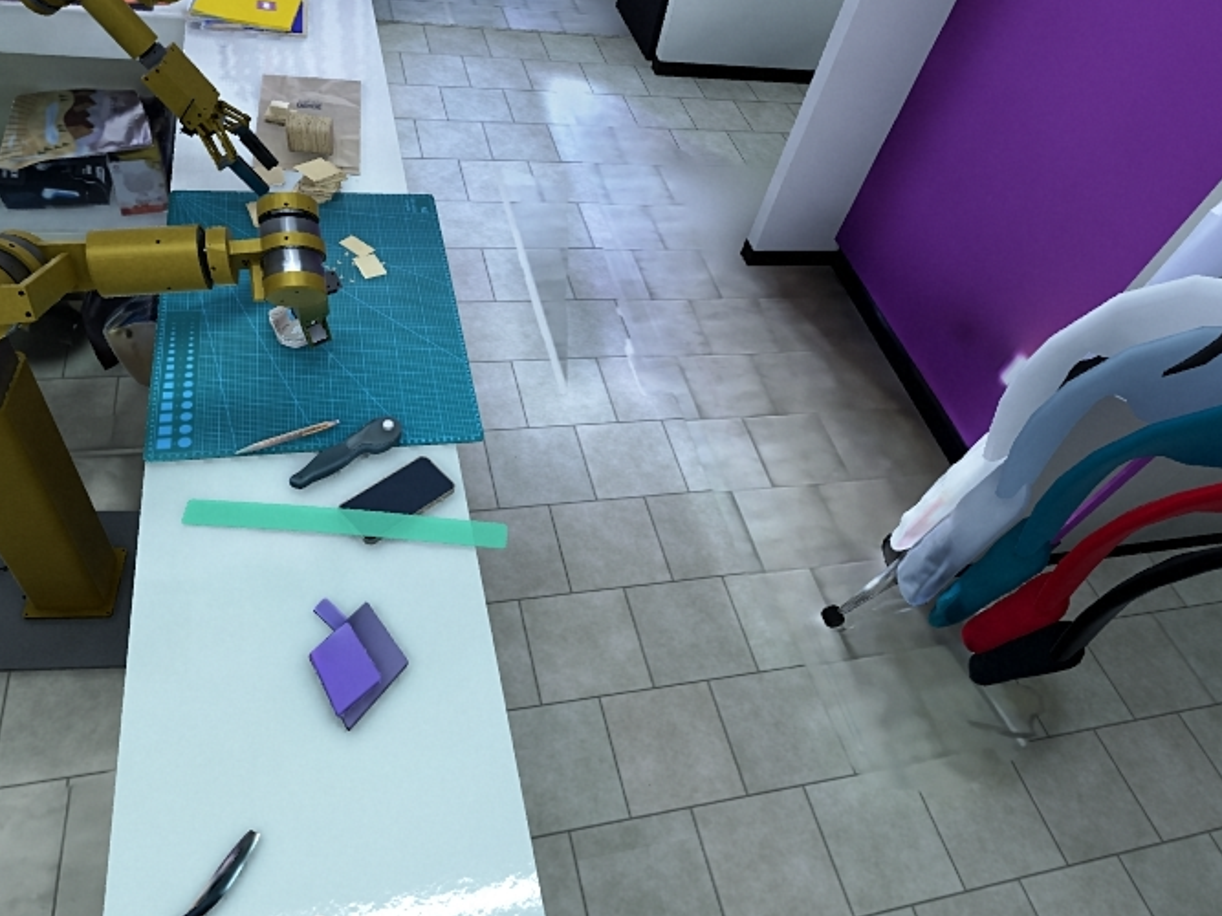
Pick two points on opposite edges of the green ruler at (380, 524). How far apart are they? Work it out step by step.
Physical span ≈ 40.6 cm
Endpoints: (185, 510), (507, 534)
Apparent span = √((507 − 185)² + (534 − 510)²) = 323 px
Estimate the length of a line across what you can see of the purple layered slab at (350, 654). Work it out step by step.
Physical span ≈ 9.4 cm
Endpoints: (318, 676), (386, 630)
Apparent span = √((386 − 318)² + (676 − 630)²) = 82 px
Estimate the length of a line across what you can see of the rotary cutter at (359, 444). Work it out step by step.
Physical span ≈ 16.9 cm
Endpoints: (289, 480), (401, 424)
Apparent span = √((401 − 289)² + (480 − 424)²) = 125 px
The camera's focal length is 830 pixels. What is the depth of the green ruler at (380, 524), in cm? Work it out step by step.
Depth = focal length × physical span ÷ apparent span = 830 × 40.6 ÷ 323 = 104.3 cm
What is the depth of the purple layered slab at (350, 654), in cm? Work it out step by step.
Depth = focal length × physical span ÷ apparent span = 830 × 9.4 ÷ 82 = 95.1 cm
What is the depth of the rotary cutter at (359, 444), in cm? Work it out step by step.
Depth = focal length × physical span ÷ apparent span = 830 × 16.9 ÷ 125 = 112.2 cm
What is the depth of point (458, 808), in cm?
88.0
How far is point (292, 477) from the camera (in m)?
1.090
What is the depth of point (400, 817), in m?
0.865
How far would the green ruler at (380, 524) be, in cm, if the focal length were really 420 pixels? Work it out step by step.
Depth = focal length × physical span ÷ apparent span = 420 × 40.6 ÷ 323 = 52.8 cm
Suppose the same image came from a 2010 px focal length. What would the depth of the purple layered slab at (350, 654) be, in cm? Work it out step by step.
Depth = focal length × physical span ÷ apparent span = 2010 × 9.4 ÷ 82 = 230.4 cm
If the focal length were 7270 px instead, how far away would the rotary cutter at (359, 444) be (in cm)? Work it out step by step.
Depth = focal length × physical span ÷ apparent span = 7270 × 16.9 ÷ 125 = 982.9 cm
